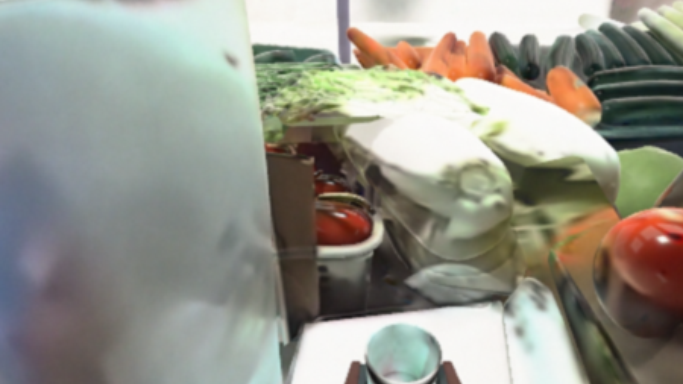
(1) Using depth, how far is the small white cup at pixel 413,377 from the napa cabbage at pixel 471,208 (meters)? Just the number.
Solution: 0.106
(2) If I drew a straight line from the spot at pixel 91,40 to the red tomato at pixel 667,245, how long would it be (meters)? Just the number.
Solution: 0.198
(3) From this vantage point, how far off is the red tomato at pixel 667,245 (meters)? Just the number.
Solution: 0.169
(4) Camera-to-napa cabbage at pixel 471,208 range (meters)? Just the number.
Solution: 0.275
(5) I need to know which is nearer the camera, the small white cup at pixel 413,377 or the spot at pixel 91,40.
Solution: spot at pixel 91,40
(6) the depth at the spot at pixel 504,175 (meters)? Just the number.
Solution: 0.288
